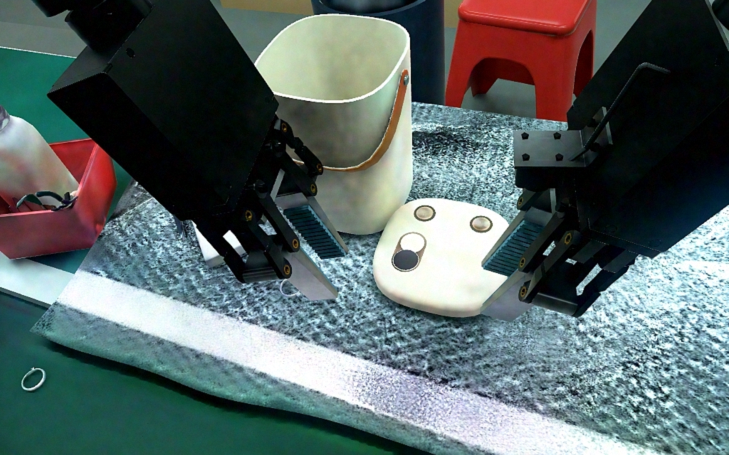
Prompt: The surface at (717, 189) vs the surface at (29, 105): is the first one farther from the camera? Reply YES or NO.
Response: NO

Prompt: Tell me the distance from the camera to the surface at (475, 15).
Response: 1231 mm

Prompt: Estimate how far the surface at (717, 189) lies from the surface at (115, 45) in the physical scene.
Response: 266 mm

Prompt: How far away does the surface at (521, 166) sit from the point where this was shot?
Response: 265 mm

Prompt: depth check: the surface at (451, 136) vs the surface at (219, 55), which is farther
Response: the surface at (451, 136)

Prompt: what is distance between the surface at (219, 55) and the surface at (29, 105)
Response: 567 mm

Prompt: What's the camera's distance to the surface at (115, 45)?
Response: 240 mm

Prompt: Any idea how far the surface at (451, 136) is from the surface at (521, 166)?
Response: 303 mm

